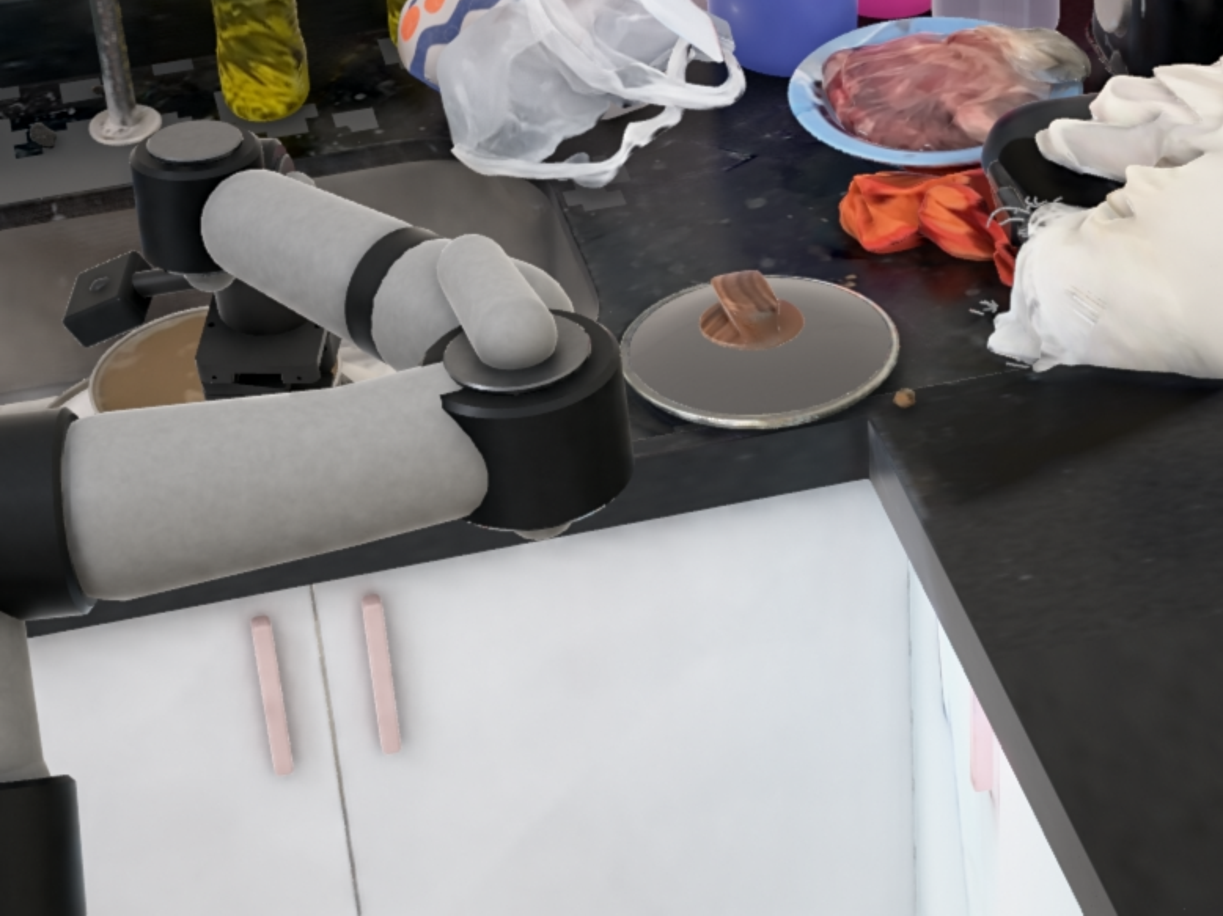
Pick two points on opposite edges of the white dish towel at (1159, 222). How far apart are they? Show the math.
Real size ≈ 20.3 cm
Edges: (1159, 67), (1159, 370)
Size in pixels = 370 - 67 = 303 px
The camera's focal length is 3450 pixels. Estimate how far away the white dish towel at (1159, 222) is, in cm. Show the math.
Depth = focal length · real size / size in pixels = 3450 · 20.3 / 303 = 231.1 cm
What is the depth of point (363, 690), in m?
2.215
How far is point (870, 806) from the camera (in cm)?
238.7
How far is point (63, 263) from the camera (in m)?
2.470
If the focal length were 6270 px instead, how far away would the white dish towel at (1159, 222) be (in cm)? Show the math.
Depth = focal length · real size / size in pixels = 6270 · 20.3 / 303 = 420.1 cm
